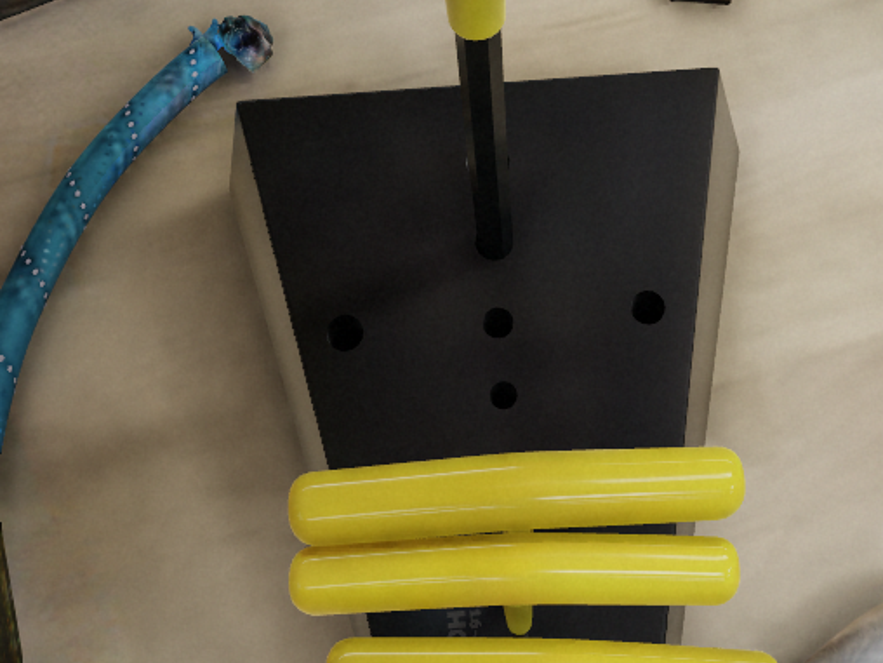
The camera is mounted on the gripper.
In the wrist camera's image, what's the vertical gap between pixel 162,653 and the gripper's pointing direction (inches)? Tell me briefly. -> 5.2in down in the tool frame.
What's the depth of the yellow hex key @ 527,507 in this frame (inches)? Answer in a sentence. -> I'd estimate 8.6in.
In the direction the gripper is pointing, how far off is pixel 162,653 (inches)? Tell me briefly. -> About 6.2in along the axis.
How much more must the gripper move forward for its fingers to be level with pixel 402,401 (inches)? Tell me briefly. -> Roughly 6.9in.
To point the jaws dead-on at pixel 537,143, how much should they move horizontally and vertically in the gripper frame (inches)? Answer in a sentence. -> The sideways and vertical offset from the gripper's axis to pixel 537,143 is 0.2in to the right and 0.5in down.
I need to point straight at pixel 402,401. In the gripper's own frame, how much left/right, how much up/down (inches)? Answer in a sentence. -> In the tool frame, pointing the fingers straight at pixel 402,401 calls for a shift of 1.2in to the left and 2.7in down.
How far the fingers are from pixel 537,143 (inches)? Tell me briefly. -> About 8.5in.
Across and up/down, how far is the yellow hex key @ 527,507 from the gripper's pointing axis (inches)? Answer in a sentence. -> It's 0.2in to the right and 1.6in down in the gripper's frame.
